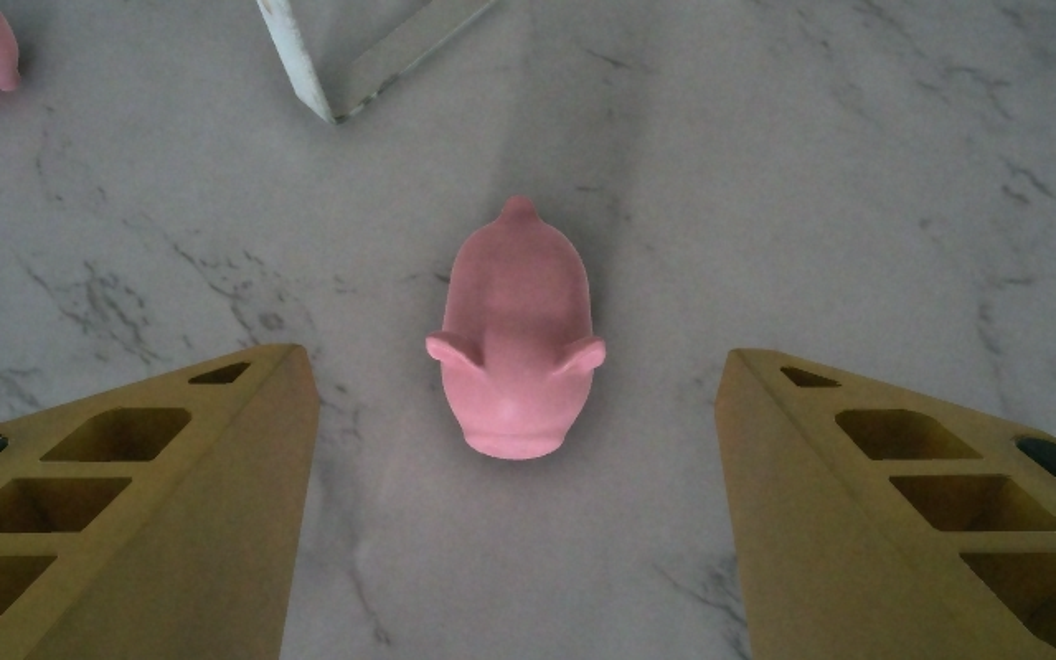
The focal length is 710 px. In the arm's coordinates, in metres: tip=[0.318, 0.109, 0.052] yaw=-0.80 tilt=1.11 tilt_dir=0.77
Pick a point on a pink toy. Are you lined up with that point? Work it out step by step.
Pink toy: at (505, 287)
Where the gripper would land if lowered straight down: (522, 426)
Offset right in the image ≈ -0.002 m
Offset up in the image ≈ 0.025 m
Image right, in the arm's axes = (cos(yaw), sin(yaw)) = (cos(-0.80), sin(-0.80)) = (0.697, -0.717)
Image up, in the arm's axes = (-sin(yaw), cos(yaw)) = (0.717, 0.697)
Move = offset right × image right + offset up × image up = -0.002 × (0.697, -0.717) + 0.025 × (0.717, 0.697) = (0.017, 0.019) m
Target = tip + move = (0.318, 0.109) + (0.017, 0.019) = (0.335, 0.128) m
Length of the move = √(0.017² + 0.019²) = 0.025 m
Lined up (within 0.02 m)? 0.025 ≥ 0.02, so no
